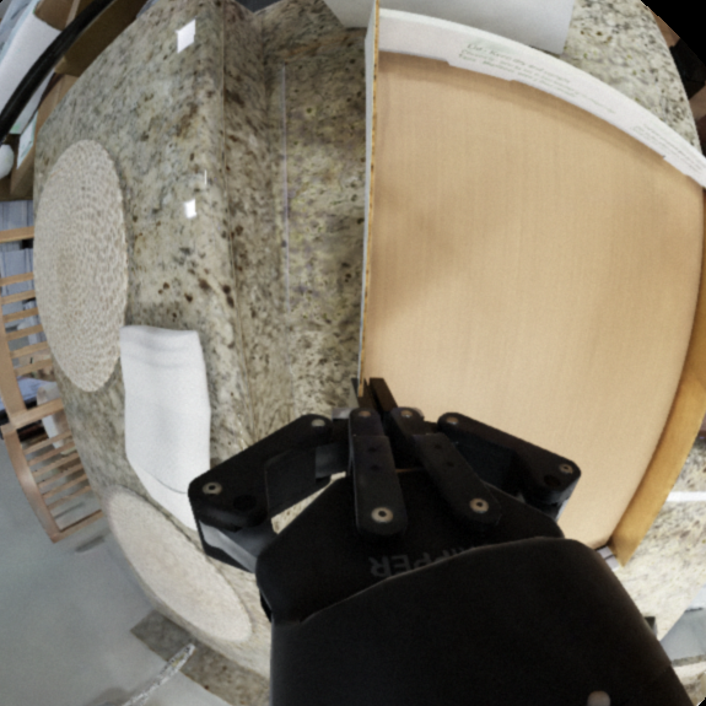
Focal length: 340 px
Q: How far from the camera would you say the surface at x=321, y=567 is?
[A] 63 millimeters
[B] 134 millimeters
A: [A]
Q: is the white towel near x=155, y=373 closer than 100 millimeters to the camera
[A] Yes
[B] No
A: [B]
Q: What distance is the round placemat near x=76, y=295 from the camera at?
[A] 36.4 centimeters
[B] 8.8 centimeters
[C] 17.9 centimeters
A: [A]
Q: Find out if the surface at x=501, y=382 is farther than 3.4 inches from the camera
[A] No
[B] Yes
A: [B]
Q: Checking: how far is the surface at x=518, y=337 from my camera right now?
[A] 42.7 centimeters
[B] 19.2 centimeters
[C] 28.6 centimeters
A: [B]
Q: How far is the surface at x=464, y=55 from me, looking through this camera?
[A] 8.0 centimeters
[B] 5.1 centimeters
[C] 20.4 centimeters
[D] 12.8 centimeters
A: [D]
